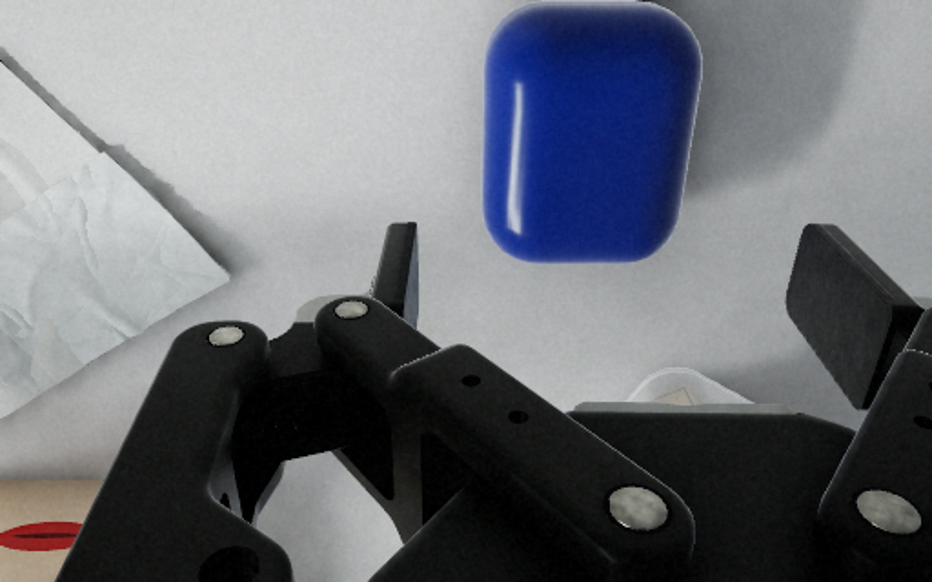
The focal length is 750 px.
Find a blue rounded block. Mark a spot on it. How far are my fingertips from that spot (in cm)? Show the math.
Where the fingertips would meet: at (598, 239), depth: about 17.2 cm
Blue rounded block: at (632, 80), depth: about 22.3 cm
Forward = object depth - fingertip depth = 22.3 - 17.2 = 5.1 cm
Right of the fingertips: about 1.9 cm
Down from the fingertips: about -5.1 cm
Straight-line distance = sqrt(forward^2 + right^2 + down^2) = sqrt(5.1^2 + 1.9^2 + (-5.1)^2) = 7.5 cm
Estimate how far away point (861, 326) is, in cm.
13.4
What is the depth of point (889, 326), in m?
0.125
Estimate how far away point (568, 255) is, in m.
0.255
